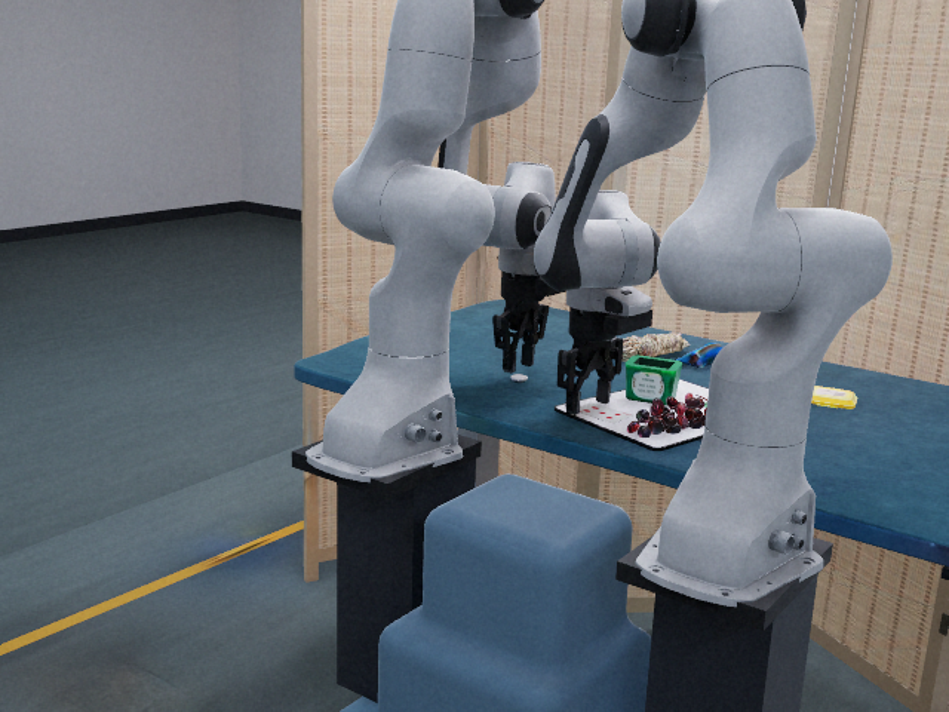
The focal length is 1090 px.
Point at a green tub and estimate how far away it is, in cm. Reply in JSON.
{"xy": [657, 376], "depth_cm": 174.9}
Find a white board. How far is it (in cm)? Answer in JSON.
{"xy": [620, 426], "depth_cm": 166.1}
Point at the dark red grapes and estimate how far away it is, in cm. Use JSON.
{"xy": [693, 416], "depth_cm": 167.3}
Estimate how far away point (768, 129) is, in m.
1.130
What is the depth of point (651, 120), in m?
1.398
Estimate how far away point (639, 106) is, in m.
1.396
